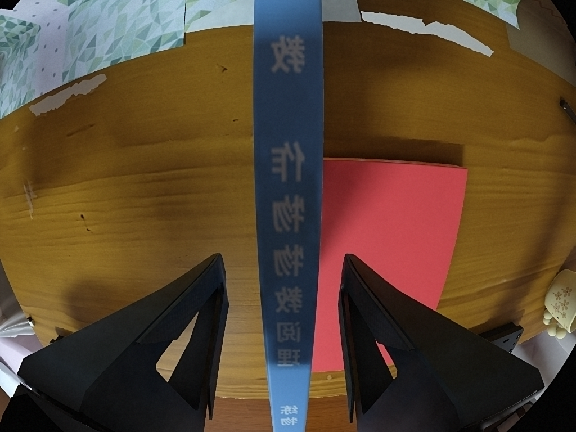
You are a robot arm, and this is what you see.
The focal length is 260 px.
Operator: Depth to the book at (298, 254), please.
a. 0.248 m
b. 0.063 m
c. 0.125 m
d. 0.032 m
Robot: b
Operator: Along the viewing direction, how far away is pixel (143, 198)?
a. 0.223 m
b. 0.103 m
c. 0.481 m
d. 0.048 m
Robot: a
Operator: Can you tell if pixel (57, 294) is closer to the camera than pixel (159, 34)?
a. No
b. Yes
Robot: a
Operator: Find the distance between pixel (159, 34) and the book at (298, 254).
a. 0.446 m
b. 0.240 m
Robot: b
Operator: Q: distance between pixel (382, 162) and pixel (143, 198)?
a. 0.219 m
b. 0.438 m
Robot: a
